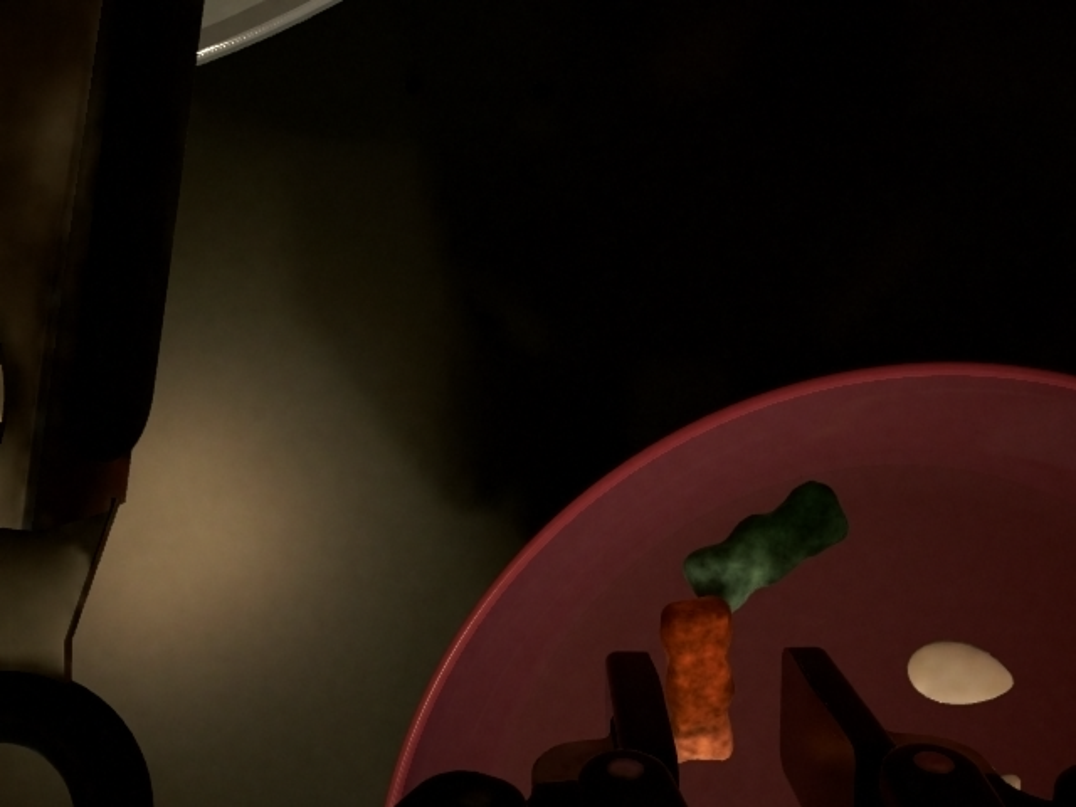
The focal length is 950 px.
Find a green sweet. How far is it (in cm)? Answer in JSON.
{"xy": [750, 565], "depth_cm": 16.5}
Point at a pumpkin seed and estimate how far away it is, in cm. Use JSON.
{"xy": [940, 676], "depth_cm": 17.1}
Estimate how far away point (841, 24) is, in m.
0.172
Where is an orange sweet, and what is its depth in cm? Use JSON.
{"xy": [698, 654], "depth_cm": 16.1}
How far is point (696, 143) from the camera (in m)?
0.173
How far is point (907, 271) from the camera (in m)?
0.174
